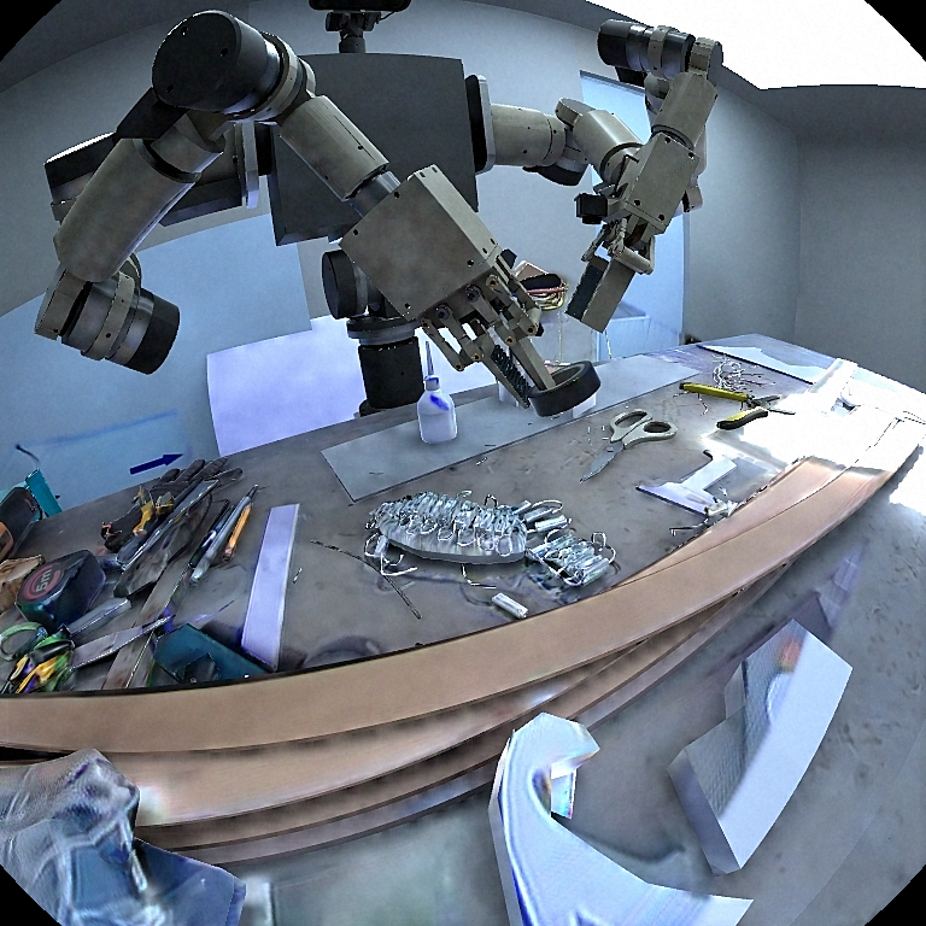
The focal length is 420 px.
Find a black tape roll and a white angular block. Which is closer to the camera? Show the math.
Black tape roll: at (580, 376), depth: about 30.0 cm
White angular block: at (789, 728), depth: about 13.0 cm
Comparison: 13.0 < 30.0
Closer: white angular block
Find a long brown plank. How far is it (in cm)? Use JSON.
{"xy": [696, 580], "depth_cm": 22.0}
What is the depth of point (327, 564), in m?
0.323
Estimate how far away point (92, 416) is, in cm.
103.8
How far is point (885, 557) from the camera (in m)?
0.227
